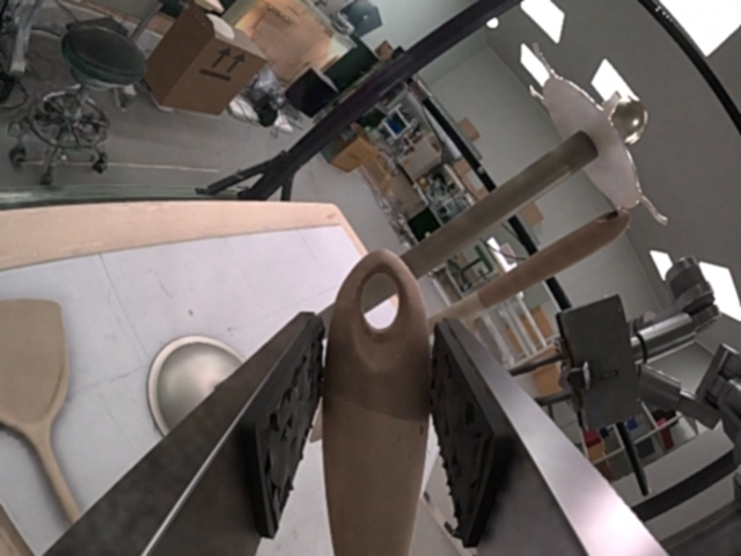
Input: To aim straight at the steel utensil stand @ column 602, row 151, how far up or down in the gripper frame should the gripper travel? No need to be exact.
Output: Nudge it 0.08 m up.
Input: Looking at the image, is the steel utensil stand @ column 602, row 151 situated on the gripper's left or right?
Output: Right, I think.
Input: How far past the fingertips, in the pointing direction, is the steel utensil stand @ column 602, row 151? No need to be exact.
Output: Estimated 0.08 m.
